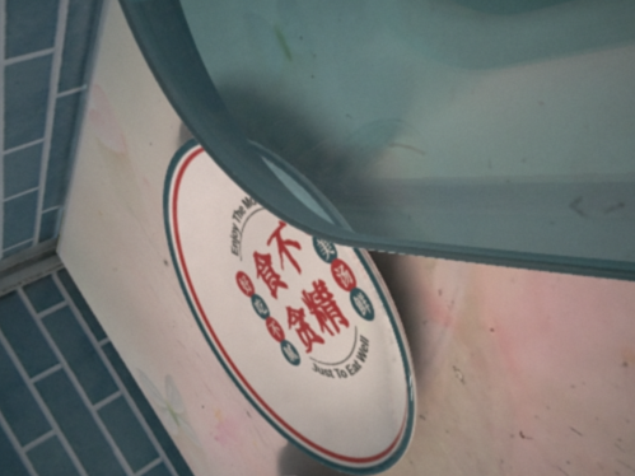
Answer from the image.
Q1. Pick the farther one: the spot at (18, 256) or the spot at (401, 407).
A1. Looks like the spot at (18, 256).

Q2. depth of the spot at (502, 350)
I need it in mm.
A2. The spot at (502, 350) sits about 250 mm away.

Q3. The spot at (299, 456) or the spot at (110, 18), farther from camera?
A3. Looks like the spot at (299, 456).

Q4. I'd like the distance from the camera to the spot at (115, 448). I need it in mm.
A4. The camera is 723 mm from the spot at (115, 448).

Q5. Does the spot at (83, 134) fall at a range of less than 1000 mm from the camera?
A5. Yes

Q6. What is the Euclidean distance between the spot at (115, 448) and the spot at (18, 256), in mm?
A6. My estimate is 248 mm.

